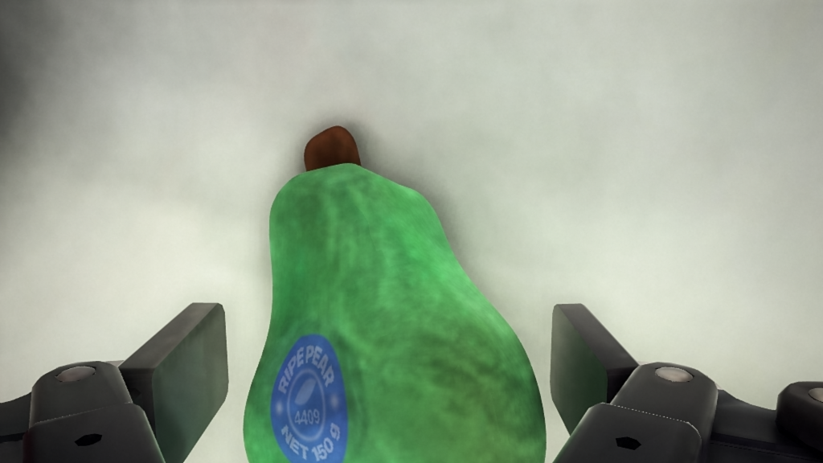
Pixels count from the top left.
Q: Is it a move to the right to line the TCP up with point [631, 337]?
A: yep
Q: Find the depth of point [133, 347].
A: 170 millimetres
Q: Does the hand's line of travel pass point [133, 347] at a distance of 50 millimetres or less?
A: nope
Q: To point the jaws dead-on at point [783, 341], how much should they move horizontally and vertically in the end effector's frame?
A: 109 millimetres to the right; 12 millimetres down
Q: Along the tool's pointing axis, how far past the tip is point [631, 337]?
A: 27 millimetres
Q: Forward gap along the gripper's axis between gripper tips and point [783, 341]?
A: 28 millimetres
